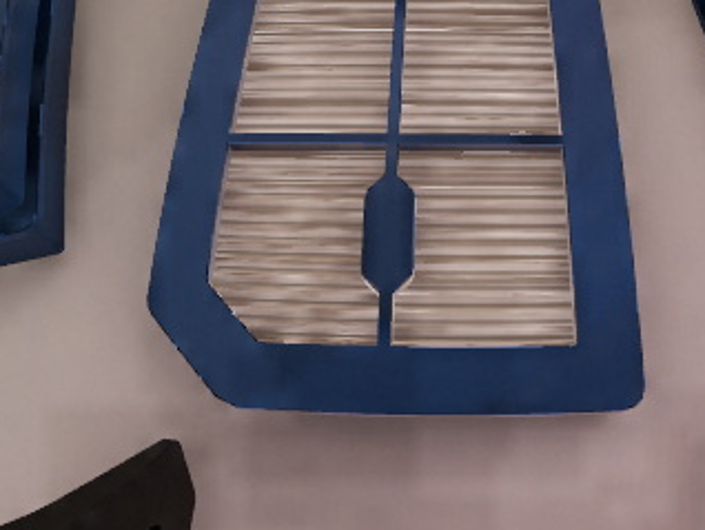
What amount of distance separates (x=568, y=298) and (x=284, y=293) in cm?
5.0

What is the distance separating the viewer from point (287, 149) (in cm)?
13.7

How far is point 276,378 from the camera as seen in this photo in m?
0.120

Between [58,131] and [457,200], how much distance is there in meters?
0.095

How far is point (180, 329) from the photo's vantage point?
12.5 cm

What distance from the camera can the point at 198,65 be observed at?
14.5 centimetres

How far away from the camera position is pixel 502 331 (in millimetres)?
121

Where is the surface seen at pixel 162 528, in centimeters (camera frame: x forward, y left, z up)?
(10.7, 3.1, -4.2)

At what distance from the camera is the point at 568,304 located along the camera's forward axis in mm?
122

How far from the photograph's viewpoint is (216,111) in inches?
5.51

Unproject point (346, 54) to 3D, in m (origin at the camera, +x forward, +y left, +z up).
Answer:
(0.146, 0.002, 0.044)

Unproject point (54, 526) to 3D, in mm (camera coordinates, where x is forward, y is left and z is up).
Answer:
(81, 37, -33)

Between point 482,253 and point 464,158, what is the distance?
0.067ft

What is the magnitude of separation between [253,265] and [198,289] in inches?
0.44

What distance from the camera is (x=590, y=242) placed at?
12.1cm

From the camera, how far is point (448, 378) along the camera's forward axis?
0.381 ft

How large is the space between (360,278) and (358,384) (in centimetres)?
2.0
